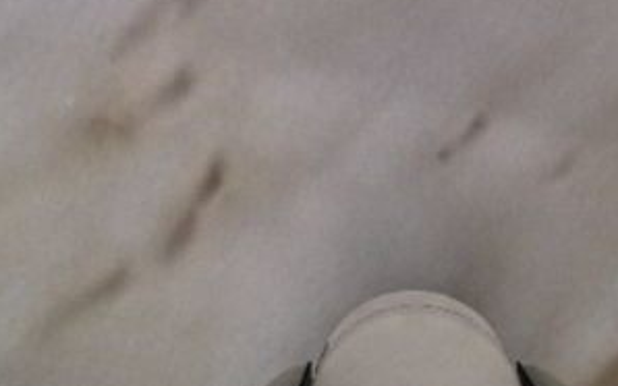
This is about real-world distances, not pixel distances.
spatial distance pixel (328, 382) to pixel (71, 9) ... 15.4 cm
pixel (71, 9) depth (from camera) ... 19.3 cm
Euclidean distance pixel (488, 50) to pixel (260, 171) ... 9.1 cm
